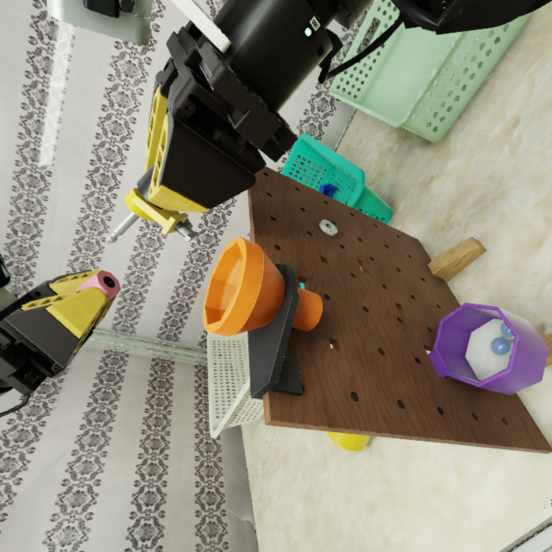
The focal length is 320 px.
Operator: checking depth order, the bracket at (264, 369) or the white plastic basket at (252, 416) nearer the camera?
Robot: the bracket
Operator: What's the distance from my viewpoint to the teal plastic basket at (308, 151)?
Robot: 74.3 cm
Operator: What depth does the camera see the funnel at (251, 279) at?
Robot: 15.4 cm
